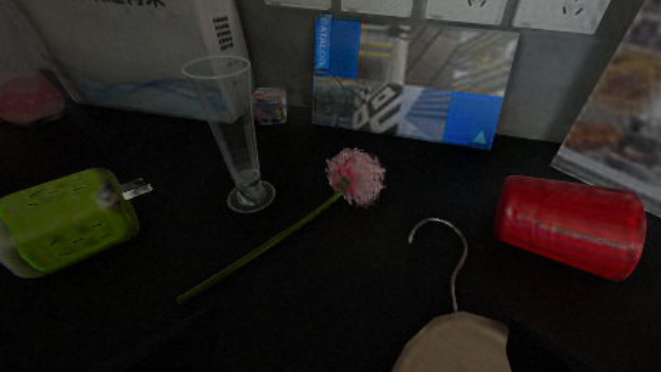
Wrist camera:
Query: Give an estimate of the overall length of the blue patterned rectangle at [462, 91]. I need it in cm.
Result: 25.0 cm end to end.
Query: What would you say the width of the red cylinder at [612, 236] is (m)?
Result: Best guess: 0.065 m.
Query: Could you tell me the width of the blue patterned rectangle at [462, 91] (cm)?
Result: Looks like 14.5 cm.
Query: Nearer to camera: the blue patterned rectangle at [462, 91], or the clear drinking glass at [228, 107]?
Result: It looks like the clear drinking glass is nearer.
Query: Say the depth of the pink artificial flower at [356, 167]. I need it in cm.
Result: The camera is 28.8 cm from the pink artificial flower at [356, 167].
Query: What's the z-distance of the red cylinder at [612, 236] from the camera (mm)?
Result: I'd estimate 213 mm.
